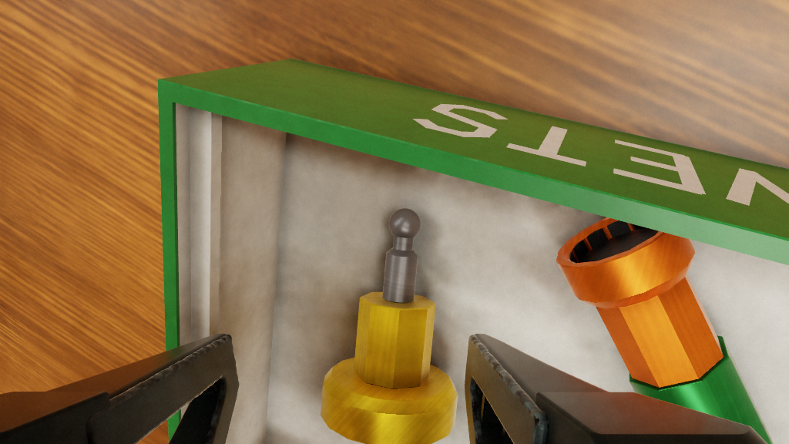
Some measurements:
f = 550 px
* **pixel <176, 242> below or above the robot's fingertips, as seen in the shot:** above
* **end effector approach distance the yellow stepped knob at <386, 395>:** 6 mm
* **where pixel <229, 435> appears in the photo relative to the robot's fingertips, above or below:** below
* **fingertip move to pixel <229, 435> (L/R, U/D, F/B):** left by 45 mm; down by 50 mm; forward by 38 mm
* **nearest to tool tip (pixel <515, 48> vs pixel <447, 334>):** pixel <447, 334>
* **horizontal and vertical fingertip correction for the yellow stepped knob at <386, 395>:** right by 8 mm; down by 13 mm
